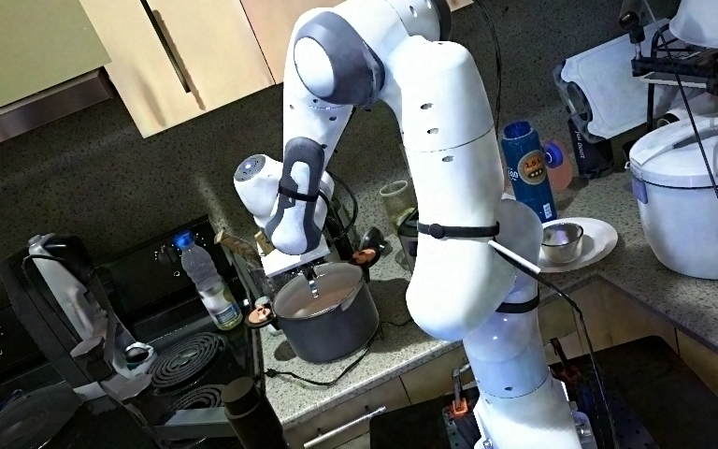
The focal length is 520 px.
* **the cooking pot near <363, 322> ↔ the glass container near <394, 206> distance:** 19 inches.
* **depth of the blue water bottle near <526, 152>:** 50 inches.
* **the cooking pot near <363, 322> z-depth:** 46 inches.
